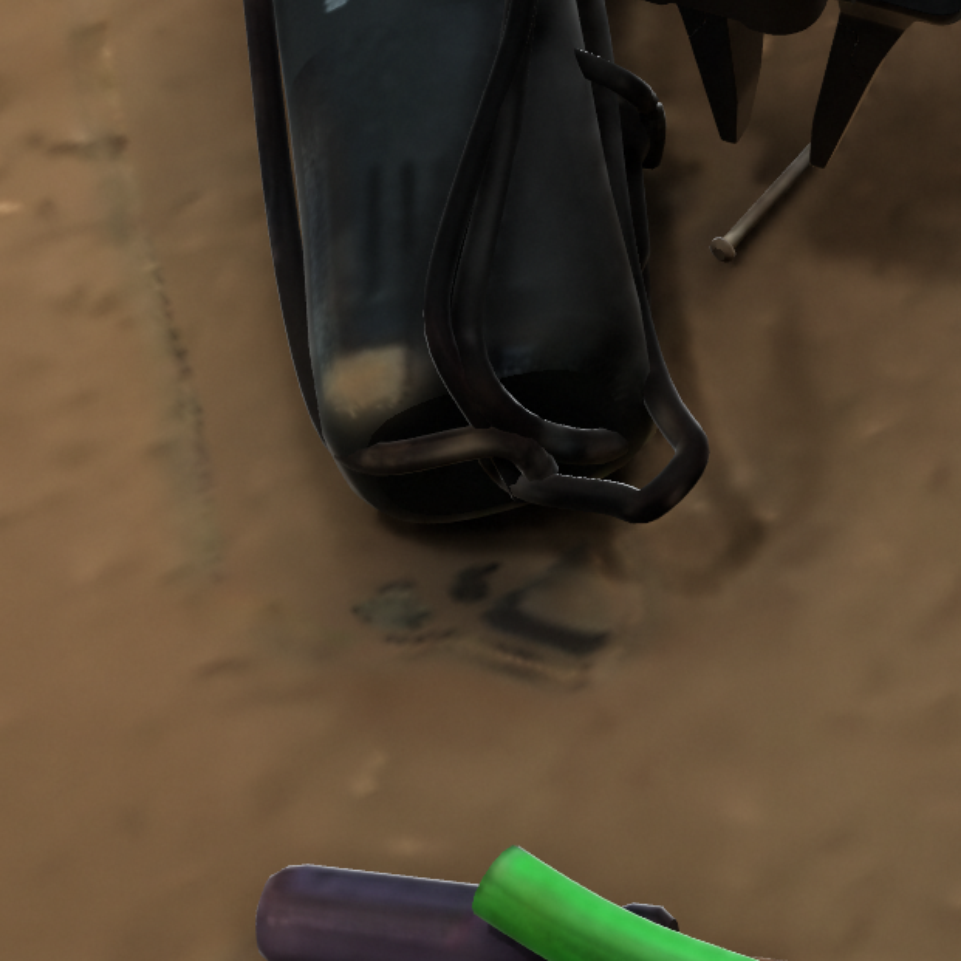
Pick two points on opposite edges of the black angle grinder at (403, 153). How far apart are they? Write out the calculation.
Real size ≈ 10.1 cm
Endpoints: (261, 172), (665, 118)
Size in pixels = √((665 - 261)² + (172 - 118)²) = 408 px
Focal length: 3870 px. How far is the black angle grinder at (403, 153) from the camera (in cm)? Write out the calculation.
Distance from the camera = focal length × real size / size in pixels = 3870 × 10.1 / 408 = 95.8 cm
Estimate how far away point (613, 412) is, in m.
0.882
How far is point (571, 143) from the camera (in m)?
0.909
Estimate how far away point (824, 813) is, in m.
0.845
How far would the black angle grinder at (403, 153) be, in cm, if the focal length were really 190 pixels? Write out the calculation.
Distance from the camera = focal length × real size / size in pixels = 190 × 10.1 / 408 = 4.7 cm
